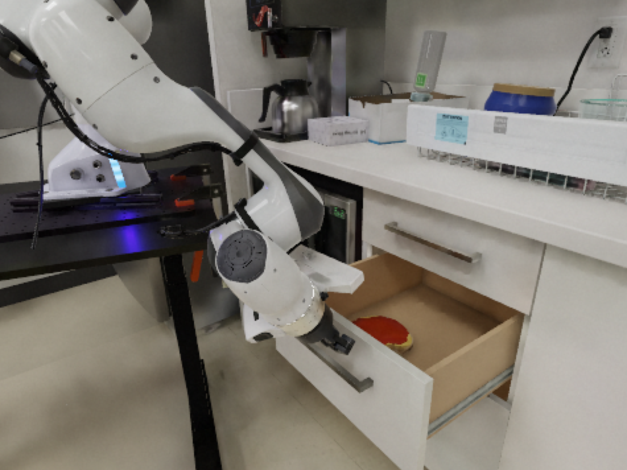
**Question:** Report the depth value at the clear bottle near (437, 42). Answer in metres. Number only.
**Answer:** 1.27

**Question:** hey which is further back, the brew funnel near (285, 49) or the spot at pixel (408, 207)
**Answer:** brew funnel near (285, 49)

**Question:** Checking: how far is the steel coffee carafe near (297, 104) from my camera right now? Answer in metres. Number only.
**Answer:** 1.40

